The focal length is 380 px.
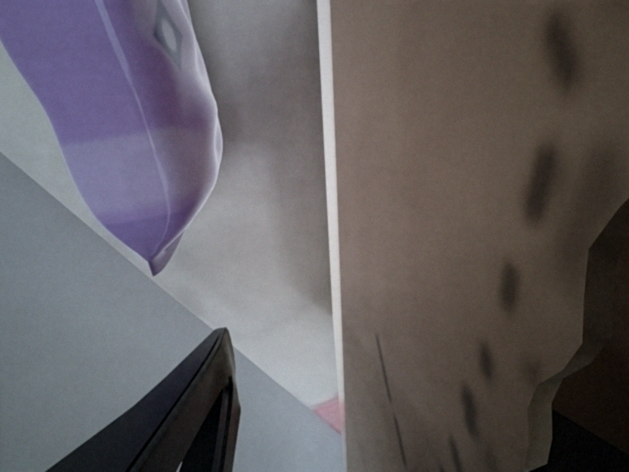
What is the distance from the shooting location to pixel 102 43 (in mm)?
94

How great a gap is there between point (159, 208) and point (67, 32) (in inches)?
1.91

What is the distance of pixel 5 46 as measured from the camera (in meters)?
0.09

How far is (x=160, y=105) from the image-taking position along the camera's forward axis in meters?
0.11

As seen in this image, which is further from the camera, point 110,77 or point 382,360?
point 110,77

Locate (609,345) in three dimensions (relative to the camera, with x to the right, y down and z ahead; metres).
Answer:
(0.115, 0.043, 0.149)

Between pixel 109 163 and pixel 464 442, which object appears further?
pixel 109 163

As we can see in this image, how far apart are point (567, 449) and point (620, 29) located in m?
0.05

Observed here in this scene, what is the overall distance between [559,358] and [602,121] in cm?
1.4

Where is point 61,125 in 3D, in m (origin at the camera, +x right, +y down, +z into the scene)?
(-0.069, -0.030, 0.104)

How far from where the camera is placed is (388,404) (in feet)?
0.20

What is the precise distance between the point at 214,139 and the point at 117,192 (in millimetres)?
44

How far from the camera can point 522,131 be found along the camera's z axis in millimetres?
24

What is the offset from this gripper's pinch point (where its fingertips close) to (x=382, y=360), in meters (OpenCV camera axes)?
(0.009, -0.008, -0.038)

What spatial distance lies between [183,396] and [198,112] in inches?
3.71

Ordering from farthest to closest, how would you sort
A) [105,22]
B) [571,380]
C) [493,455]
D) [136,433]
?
[571,380]
[105,22]
[136,433]
[493,455]

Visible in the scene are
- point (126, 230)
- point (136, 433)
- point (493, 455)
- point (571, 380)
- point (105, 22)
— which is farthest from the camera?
point (571, 380)

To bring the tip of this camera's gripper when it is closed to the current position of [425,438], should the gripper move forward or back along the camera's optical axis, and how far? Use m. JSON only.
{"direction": "back", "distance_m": 0.052}

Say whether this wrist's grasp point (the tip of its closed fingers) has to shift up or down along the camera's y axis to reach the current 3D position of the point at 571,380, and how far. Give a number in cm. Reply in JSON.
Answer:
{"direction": "down", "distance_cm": 3.8}

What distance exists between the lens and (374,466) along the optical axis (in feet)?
0.26

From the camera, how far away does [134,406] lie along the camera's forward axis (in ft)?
0.21

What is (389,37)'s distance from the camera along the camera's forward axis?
4.1 centimetres

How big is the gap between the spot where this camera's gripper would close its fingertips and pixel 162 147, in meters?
0.07

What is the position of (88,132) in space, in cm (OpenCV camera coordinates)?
(-6.2, -2.8, 10.5)

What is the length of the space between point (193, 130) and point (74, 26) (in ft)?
0.13

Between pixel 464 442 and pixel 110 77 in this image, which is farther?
pixel 110 77

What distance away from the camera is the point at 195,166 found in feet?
0.40
